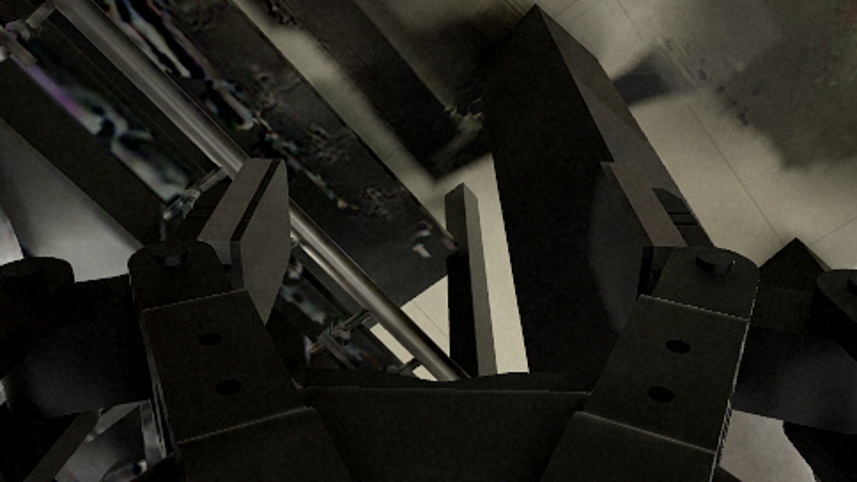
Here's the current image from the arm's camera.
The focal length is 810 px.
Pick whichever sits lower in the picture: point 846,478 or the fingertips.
point 846,478
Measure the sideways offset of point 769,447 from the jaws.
right: 197 millimeters
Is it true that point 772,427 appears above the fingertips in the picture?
no
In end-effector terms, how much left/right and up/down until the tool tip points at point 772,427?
right: 205 millimeters, down: 259 millimeters
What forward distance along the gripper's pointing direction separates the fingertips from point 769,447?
235 millimeters
